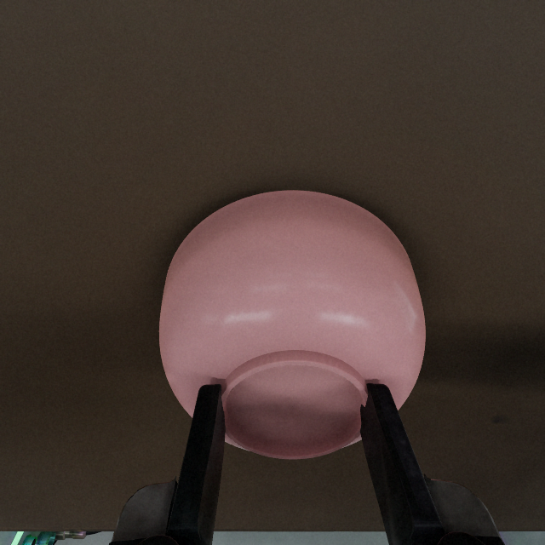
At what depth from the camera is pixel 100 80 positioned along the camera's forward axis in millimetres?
111

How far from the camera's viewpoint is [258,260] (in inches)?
3.63

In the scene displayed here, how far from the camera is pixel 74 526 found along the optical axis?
29.6 cm

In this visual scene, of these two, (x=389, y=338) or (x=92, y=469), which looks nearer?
(x=389, y=338)

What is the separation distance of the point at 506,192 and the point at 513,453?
0.768 feet

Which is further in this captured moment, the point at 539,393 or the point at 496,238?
the point at 539,393

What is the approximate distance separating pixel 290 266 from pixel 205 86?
7.8 cm

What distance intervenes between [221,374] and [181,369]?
1.6 centimetres

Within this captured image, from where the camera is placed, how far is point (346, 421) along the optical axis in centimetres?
10.5

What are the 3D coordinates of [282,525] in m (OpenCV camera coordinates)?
(0.010, 0.258, 0.306)

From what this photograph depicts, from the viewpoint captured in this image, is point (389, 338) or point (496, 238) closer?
point (389, 338)

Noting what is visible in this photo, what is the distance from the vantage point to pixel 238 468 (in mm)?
249

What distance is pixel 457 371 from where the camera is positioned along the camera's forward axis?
19.5cm

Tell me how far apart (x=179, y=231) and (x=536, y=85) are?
0.155m

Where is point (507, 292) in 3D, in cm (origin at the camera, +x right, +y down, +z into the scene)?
(12.8, 1.1, 16.4)

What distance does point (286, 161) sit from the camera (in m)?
0.126

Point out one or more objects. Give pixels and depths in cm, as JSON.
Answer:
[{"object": "pink bowl", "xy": [320, 283], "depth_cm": 8.8}]

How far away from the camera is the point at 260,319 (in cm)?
8.8
